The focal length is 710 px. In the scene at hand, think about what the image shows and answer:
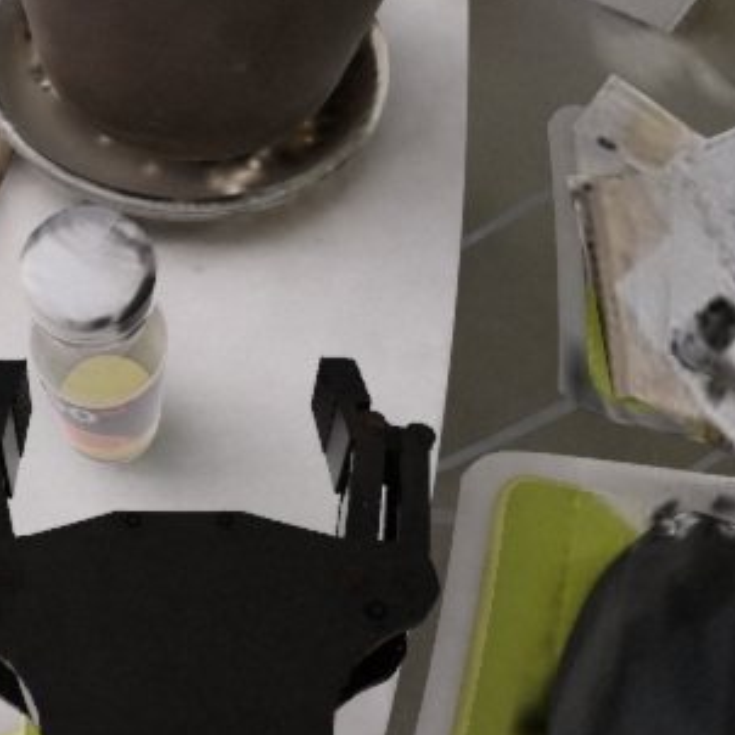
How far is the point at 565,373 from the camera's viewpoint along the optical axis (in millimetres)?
819

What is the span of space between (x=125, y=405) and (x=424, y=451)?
137 millimetres

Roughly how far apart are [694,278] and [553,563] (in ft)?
1.296

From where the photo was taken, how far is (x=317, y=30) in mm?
311

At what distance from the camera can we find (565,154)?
36.33 inches

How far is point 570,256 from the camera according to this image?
2.859ft

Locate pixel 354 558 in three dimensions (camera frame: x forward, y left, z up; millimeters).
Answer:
(124, 2, -34)

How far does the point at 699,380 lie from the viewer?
80.1 centimetres

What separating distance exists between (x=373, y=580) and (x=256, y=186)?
34.5 centimetres

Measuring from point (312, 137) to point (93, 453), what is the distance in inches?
9.98

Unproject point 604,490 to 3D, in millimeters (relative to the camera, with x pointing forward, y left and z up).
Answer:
(759, -267, -138)

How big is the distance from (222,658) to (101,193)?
0.315 metres

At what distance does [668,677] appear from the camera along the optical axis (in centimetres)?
60.6

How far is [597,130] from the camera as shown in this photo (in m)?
0.895

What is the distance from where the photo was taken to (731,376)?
2.594ft

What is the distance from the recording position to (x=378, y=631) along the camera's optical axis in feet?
0.371

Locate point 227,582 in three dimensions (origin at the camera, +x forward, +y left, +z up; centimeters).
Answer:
(11.4, 2.2, -3.7)

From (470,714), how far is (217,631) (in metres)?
0.624
